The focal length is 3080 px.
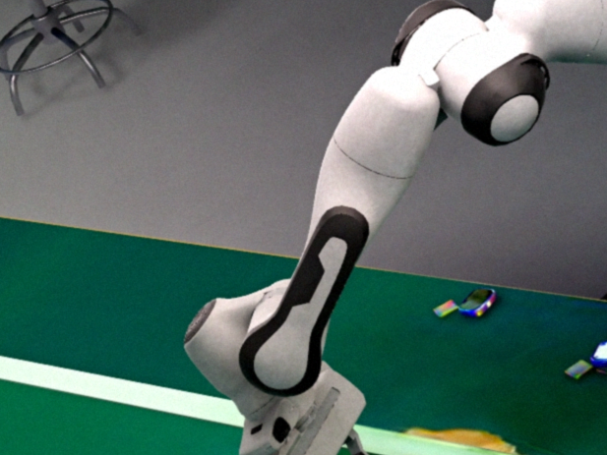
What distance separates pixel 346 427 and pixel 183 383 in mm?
465

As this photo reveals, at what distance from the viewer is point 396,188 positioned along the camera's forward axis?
3688mm

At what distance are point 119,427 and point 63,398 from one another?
159mm

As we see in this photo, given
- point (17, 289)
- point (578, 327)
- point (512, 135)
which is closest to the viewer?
point (512, 135)

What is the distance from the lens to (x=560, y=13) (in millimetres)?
3670

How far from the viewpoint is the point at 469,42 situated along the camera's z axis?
3667 mm

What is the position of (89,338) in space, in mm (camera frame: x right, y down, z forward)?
(-316, 164, 4530)

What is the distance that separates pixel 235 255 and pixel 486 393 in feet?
2.215

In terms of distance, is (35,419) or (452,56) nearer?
(452,56)

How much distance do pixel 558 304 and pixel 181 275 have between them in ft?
2.312

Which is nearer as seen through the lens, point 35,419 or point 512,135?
point 512,135

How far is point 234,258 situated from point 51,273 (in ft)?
1.139

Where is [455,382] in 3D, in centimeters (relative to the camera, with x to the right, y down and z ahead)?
(20.0, 20.4, 404.2)

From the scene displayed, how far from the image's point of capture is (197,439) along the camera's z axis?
4185mm

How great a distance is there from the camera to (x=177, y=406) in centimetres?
426.8

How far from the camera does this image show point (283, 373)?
3.712 meters

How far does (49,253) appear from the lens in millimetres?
4797

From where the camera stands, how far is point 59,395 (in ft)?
14.536

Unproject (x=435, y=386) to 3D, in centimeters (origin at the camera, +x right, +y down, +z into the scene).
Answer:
(17.4, 21.0, 405.4)

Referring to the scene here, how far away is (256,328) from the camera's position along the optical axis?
146.68 inches

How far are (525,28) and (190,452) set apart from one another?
847mm

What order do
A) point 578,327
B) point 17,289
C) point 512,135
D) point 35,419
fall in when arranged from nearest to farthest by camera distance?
point 512,135, point 578,327, point 35,419, point 17,289

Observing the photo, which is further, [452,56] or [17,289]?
[17,289]
